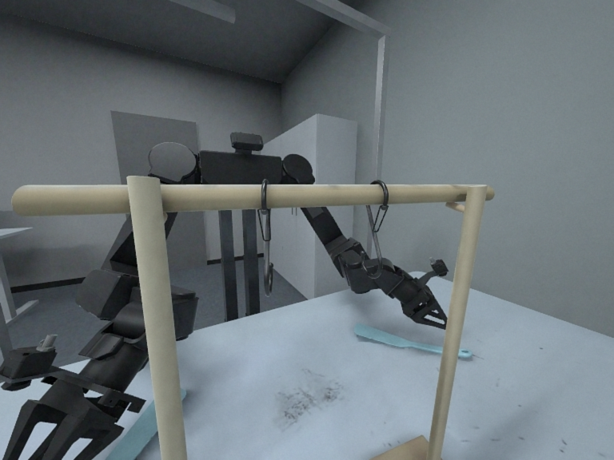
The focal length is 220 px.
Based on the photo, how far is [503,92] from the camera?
1113mm

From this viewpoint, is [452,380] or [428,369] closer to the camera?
[452,380]

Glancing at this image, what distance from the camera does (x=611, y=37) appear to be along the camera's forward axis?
826mm

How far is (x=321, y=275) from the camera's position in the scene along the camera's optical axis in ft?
6.932

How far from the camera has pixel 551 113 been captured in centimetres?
97.5

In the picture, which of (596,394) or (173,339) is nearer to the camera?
(173,339)

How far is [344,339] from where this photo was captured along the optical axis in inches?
21.90

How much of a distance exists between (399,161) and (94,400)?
1.881 meters

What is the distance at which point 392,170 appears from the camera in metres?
1.743

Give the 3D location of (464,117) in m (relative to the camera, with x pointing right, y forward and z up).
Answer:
(0.931, 1.276, 0.665)

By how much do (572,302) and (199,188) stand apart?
154.6 centimetres

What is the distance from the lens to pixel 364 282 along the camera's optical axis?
508 millimetres

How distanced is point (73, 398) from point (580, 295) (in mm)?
1621

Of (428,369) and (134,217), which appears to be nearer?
(134,217)

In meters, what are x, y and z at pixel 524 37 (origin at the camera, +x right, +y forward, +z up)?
(1.039, 1.031, 0.921)

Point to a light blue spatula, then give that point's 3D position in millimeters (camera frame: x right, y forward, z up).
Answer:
(400, 341), at (235, 538, -279)

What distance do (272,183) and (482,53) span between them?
1.405m

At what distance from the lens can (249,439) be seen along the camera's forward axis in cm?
33.0

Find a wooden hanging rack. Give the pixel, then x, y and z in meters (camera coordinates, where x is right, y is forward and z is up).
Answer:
[152, 243], at (-0.089, 0.124, -0.008)
